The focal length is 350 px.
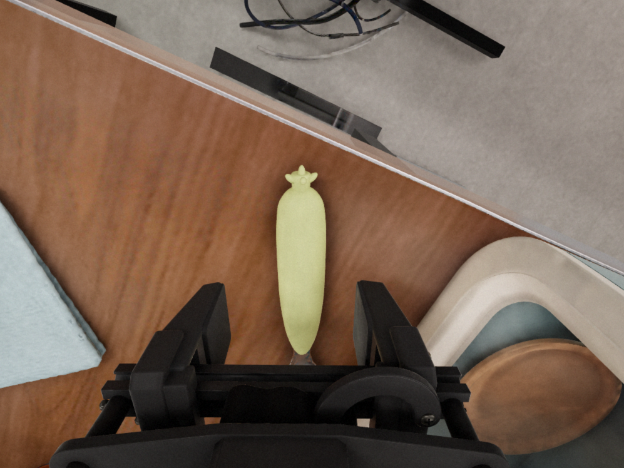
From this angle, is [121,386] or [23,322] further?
[23,322]

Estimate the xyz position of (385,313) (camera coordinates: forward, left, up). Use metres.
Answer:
(0.112, -0.023, -0.025)

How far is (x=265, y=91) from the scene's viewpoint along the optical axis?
0.774m

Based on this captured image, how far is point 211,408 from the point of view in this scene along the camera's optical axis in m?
0.096

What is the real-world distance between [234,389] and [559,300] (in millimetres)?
109

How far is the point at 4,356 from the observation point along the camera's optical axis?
0.188m

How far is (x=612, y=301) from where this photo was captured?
0.333 feet

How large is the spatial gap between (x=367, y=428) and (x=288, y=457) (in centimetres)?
1.8

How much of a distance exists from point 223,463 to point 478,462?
0.055 m

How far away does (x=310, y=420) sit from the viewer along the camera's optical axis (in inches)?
3.42

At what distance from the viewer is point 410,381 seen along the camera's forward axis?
0.082 meters

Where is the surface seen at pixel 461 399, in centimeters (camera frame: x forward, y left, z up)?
(9.5, -4.1, -4.5)

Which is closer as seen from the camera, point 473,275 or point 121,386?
point 121,386

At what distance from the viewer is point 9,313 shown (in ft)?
0.579

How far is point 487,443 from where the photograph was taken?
0.259 ft

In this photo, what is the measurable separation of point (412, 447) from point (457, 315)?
0.102m

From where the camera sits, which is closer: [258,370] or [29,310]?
[258,370]
